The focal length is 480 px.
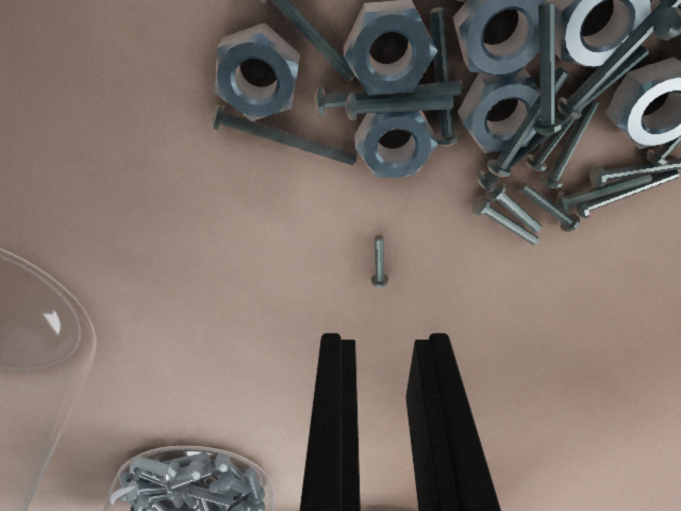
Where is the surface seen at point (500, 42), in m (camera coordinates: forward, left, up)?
(0.113, -0.037, 0.050)

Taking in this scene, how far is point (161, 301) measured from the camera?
0.555 ft

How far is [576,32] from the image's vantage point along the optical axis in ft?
0.335

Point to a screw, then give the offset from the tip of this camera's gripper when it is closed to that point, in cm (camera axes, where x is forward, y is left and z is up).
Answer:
(409,104), offset (0.4, -0.7, 6.1)

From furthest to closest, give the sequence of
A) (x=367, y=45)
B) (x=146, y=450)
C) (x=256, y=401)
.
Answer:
(x=146, y=450) > (x=256, y=401) > (x=367, y=45)

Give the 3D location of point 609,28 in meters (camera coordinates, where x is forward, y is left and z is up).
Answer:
(0.108, -0.060, 0.051)

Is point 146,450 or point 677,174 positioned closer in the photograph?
point 677,174

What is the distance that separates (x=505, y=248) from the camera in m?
0.154

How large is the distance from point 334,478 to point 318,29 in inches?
3.69

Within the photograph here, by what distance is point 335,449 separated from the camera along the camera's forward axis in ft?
0.270

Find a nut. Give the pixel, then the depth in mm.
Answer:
(476, 51), 104 mm

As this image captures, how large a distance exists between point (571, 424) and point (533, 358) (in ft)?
0.196

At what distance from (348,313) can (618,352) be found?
110 millimetres

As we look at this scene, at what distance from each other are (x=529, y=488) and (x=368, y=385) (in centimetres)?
13.8

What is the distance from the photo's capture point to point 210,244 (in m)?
0.152

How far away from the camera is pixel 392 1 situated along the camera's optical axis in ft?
0.344

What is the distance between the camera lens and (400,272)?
161 millimetres

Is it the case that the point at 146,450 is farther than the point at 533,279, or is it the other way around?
the point at 146,450

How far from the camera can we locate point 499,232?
15.0 centimetres
